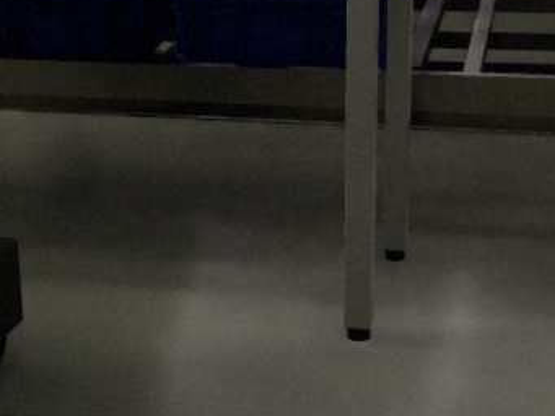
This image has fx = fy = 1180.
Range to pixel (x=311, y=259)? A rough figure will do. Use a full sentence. The distance between the lens and pixel (x=311, y=259) is 7 feet.
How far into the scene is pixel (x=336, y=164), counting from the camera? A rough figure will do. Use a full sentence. From the viewpoint of this photo, pixel (x=336, y=164) is 9 feet away.
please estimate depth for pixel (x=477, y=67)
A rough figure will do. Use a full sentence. The distance between the camera and pixel (x=477, y=67) comes out to 7 feet.
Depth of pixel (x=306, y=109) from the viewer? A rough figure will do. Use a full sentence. From the lens, pixel (x=306, y=109) is about 7 feet away.
